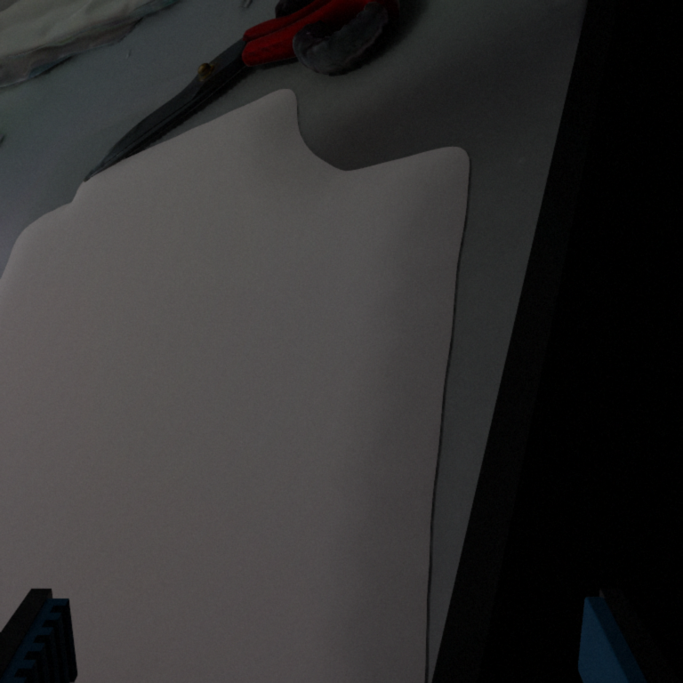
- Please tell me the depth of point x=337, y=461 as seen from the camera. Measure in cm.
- 33.0 cm
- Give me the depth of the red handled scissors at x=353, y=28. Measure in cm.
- 48.2 cm
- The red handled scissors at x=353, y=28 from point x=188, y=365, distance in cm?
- 22.5 cm
